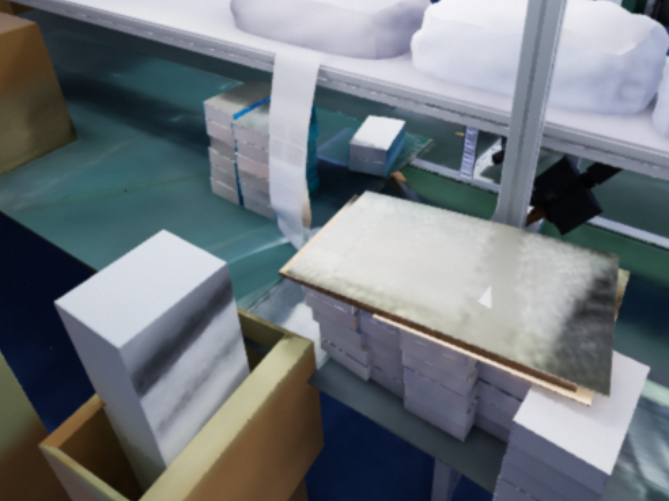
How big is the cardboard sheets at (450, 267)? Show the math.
Actual size ≈ 48.8 cm
Edges: (330, 218), (614, 335)
Size in pixels = sqrt((614 - 330)^2 + (335 - 218)^2) = 307 px
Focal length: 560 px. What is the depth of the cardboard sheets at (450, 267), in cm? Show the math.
Depth = focal length * actual size / size in pixels = 560 * 48.8 / 307 = 89.0 cm
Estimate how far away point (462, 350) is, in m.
0.727
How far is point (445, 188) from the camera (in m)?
1.486
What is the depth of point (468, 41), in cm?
92.4
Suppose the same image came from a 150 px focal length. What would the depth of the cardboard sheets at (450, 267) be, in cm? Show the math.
Depth = focal length * actual size / size in pixels = 150 * 48.8 / 307 = 23.8 cm
